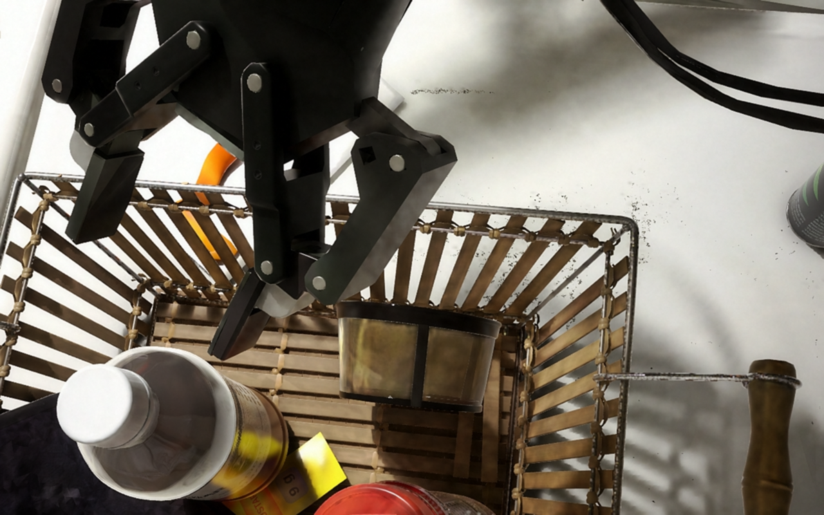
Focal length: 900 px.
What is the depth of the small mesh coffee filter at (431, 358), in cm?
47.1
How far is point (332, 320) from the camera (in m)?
0.542
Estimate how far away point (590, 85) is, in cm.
57.5
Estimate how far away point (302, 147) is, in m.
0.280
